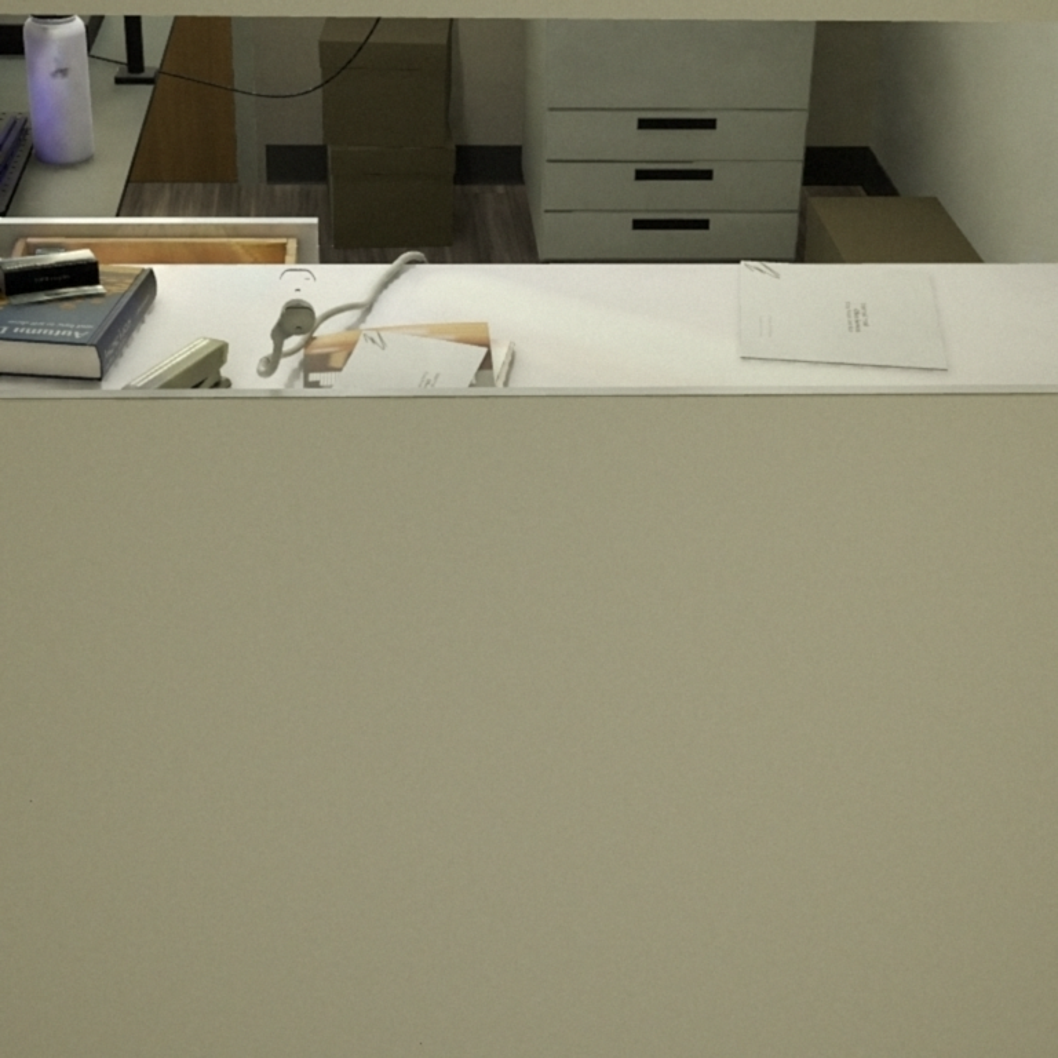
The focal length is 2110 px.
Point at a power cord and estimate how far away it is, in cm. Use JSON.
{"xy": [291, 317], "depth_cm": 203.0}
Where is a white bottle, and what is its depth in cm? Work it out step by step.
Pixel: (65, 53)
Endpoints: (53, 19), (64, 165)
Size in pixels = sqrt((64 - 53)^2 + (165 - 19)^2) = 146 px
Actual size: about 21.5 cm
Distance from the camera = focal length * actual size / size in pixels = 2110 * 21.5 / 146 = 310.7 cm
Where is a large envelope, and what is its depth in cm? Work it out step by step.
Pixel: (854, 305)
Endpoints: (739, 309), (937, 321)
Size in pixels = sqrt((937 - 739)^2 + (321 - 309)^2) = 198 px
Actual size: about 23.7 cm
Distance from the camera = focal length * actual size / size in pixels = 2110 * 23.7 / 198 = 252.6 cm
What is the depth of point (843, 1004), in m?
2.484
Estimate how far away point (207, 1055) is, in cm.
245.6
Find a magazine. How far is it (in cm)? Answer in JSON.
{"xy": [320, 367], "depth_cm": 231.8}
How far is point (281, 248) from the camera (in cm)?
291.9
